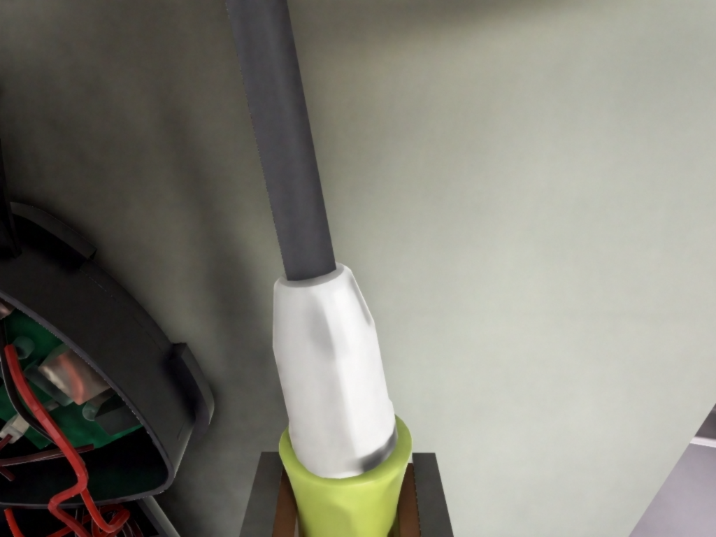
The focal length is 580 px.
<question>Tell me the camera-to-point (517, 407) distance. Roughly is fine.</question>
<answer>~15 cm.</answer>
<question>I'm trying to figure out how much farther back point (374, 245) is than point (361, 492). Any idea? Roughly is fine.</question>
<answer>~6 cm.</answer>
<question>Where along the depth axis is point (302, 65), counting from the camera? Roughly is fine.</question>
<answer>~11 cm.</answer>
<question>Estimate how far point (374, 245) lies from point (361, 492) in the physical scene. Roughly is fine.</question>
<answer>~7 cm.</answer>
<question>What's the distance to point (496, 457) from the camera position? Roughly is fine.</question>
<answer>~16 cm.</answer>
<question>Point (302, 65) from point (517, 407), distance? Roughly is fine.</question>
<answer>~10 cm.</answer>
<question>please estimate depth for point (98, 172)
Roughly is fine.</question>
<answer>~12 cm.</answer>
